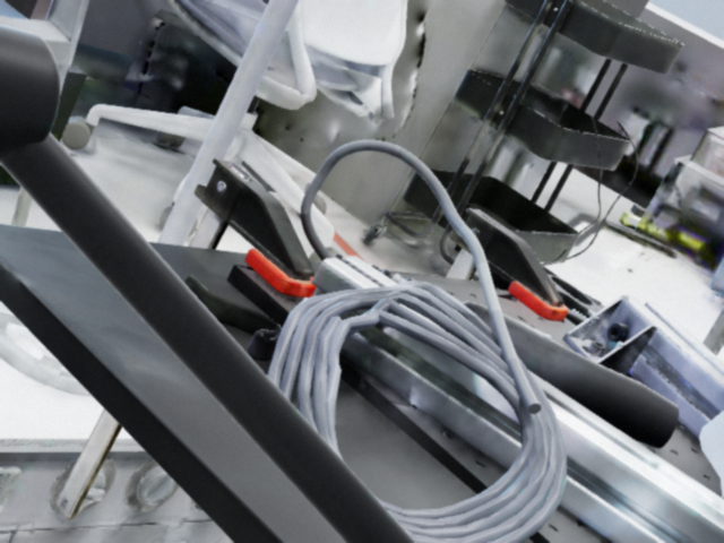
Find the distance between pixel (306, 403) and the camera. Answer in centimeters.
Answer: 68.4 centimeters
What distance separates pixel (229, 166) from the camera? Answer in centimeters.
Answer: 86.8 centimeters
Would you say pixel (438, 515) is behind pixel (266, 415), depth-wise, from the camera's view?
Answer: yep
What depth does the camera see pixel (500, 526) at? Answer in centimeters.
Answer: 64.5 centimeters
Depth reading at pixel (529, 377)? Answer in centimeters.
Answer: 71.0 centimeters
